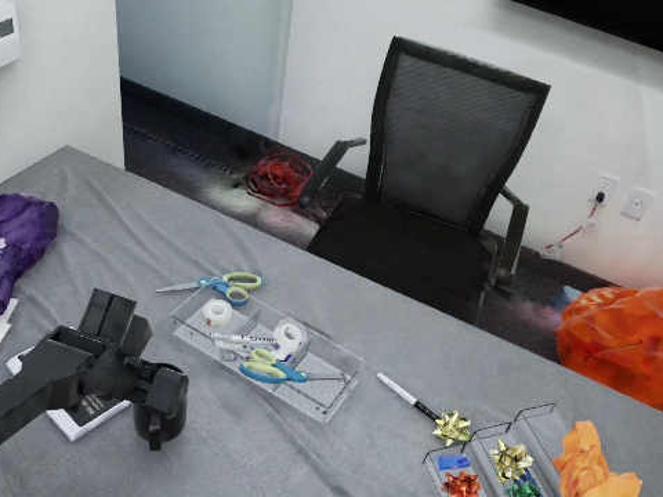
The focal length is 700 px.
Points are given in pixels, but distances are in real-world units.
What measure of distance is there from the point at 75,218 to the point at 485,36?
4.827 feet

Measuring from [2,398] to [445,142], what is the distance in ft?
4.932

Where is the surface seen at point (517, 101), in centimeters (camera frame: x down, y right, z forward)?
(-39.4, 49.8, 186.4)

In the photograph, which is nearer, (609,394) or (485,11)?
(609,394)

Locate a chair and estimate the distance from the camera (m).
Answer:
(466, 142), 1.955 m

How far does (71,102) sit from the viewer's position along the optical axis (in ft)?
5.278

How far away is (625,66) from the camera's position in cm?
214.4

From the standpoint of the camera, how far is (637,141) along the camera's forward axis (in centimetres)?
225.1

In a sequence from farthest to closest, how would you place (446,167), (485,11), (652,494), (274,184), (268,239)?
(274,184)
(485,11)
(446,167)
(268,239)
(652,494)

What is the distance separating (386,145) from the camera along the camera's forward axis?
203.0 cm

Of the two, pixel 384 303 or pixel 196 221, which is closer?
pixel 384 303

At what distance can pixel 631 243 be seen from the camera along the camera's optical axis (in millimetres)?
2456

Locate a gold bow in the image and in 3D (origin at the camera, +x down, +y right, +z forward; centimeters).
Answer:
(459,425), at (30.3, 21.8, 118.9)

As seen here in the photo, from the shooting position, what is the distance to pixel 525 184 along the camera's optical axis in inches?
99.14

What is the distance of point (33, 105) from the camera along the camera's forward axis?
1.508 meters

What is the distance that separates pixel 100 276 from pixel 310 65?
1546 millimetres

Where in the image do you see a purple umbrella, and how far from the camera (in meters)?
[33,221], 1.349 meters

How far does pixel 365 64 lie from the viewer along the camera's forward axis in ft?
8.355

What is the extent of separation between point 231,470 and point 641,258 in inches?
74.55

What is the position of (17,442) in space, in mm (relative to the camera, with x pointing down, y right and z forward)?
(296, -479, 1074)
